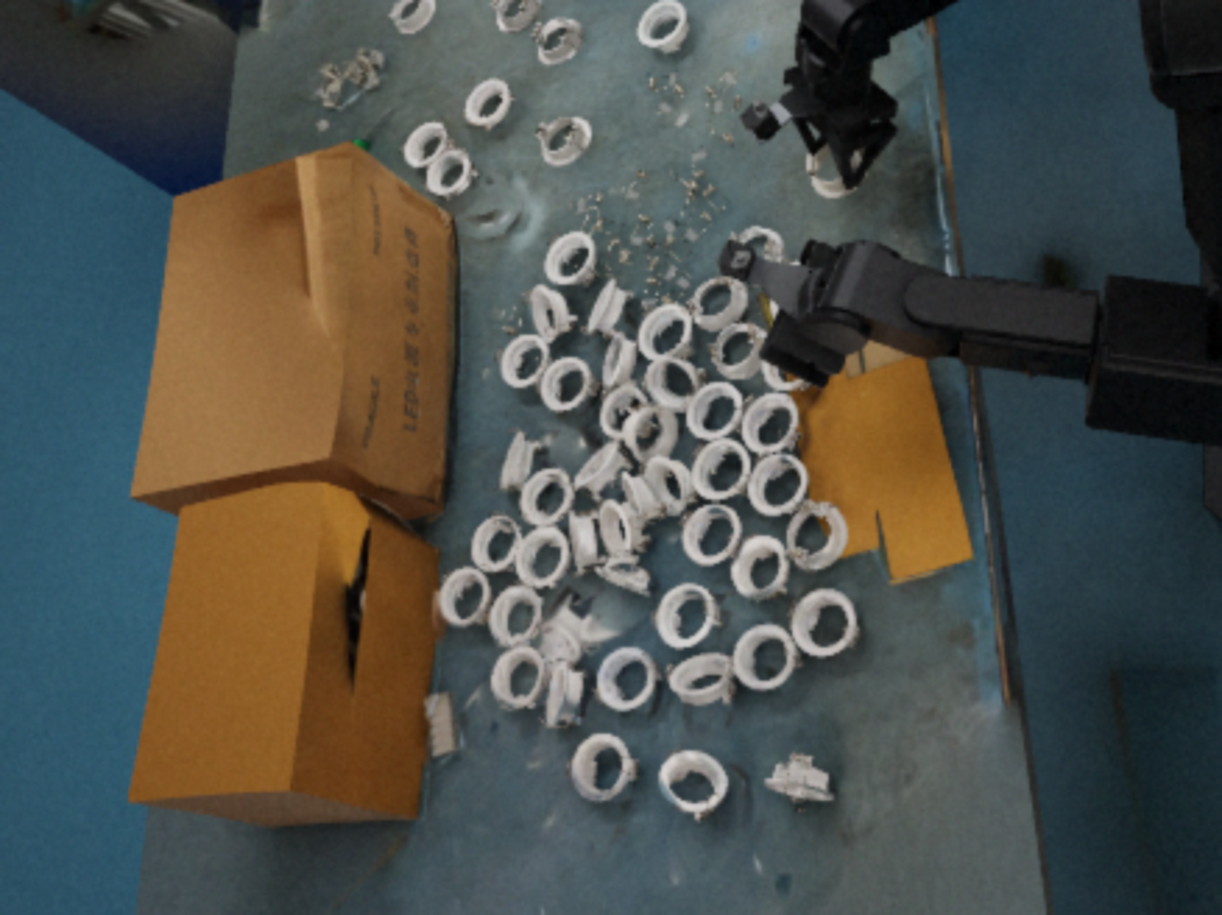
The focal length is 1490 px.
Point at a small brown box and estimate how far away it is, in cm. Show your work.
Pixel: (277, 645)
Endpoints: (272, 825), (332, 485)
Span in pixels = √((332 - 272)² + (825 - 485)²) = 345 px
Actual span ≈ 35.3 cm
Distance from the camera = focal length × actual span / span in pixels = 1490 × 35.3 / 345 = 152.5 cm
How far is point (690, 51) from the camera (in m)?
1.698
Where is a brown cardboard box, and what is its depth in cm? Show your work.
Pixel: (305, 252)
Endpoints: (159, 324), (459, 334)
Span in pixels = √((459 - 159)² + (334 - 324)²) = 300 px
Actual span ≈ 32.3 cm
Distance from the camera = focal length × actual span / span in pixels = 1490 × 32.3 / 300 = 160.4 cm
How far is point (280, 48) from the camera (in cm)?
204.8
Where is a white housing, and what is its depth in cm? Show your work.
Pixel: (450, 581)
Endpoints: (464, 569), (464, 627)
Span in pixels = 627 - 569 = 58 px
Actual span ≈ 6.1 cm
Distance from the camera = focal length × actual span / span in pixels = 1490 × 6.1 / 58 = 156.7 cm
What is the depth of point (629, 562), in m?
1.430
